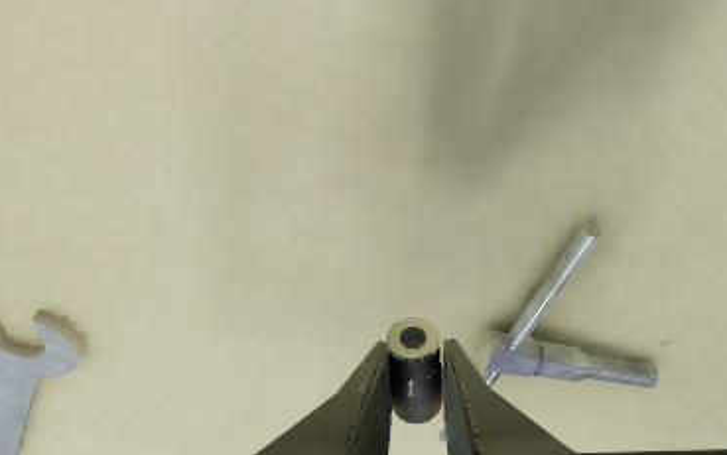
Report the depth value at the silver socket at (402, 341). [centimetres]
The silver socket at (402, 341) sits about 13.9 centimetres away.

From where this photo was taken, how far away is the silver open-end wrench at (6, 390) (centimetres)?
25.7 centimetres, roughly.

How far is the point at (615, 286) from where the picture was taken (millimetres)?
The point at (615, 286) sits about 191 millimetres away.

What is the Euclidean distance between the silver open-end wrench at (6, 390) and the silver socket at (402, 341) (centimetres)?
It's about 18.9 centimetres.

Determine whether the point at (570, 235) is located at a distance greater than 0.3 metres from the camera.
no

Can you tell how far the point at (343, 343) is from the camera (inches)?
Around 8.9 inches.

